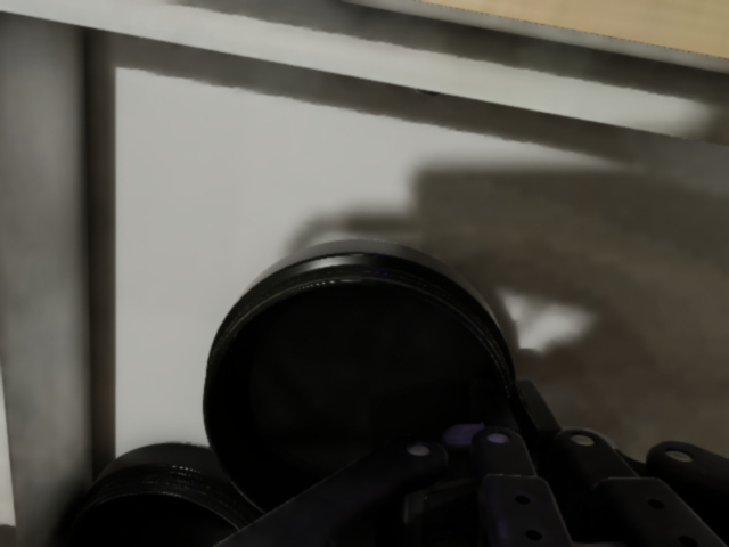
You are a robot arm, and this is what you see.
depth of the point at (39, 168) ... 17.6 cm
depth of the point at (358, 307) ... 17.0 cm
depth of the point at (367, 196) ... 20.0 cm
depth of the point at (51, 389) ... 20.8 cm
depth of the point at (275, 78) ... 18.7 cm
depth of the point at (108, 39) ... 18.6 cm
